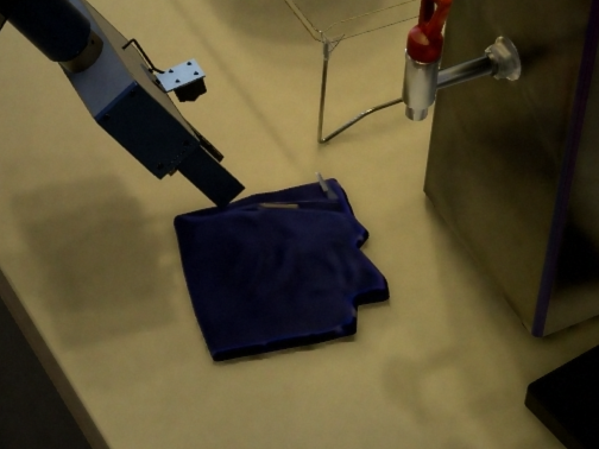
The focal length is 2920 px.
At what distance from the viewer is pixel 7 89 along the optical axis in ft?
8.227

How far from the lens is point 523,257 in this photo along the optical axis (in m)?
2.312

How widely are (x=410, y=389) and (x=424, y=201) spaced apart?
203 mm

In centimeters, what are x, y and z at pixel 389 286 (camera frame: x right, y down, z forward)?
(7.3, 5.1, 238.4)

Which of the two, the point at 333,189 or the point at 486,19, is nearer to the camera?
the point at 486,19

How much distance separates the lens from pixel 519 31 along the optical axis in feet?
7.178

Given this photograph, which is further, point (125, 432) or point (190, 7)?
point (190, 7)

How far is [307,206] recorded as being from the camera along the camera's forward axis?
95.32 inches

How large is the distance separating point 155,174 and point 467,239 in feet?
0.949

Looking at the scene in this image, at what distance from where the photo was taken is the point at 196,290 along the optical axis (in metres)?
2.355

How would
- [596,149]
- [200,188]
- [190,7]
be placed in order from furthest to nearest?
[190,7] → [200,188] → [596,149]

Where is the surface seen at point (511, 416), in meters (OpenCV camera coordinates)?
(0.167, 0.151, 2.301)

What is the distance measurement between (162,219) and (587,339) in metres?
0.365

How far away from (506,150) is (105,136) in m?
0.385

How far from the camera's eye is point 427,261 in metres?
2.404

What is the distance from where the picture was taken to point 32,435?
258.8 centimetres

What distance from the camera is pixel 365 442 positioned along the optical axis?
7.465 feet

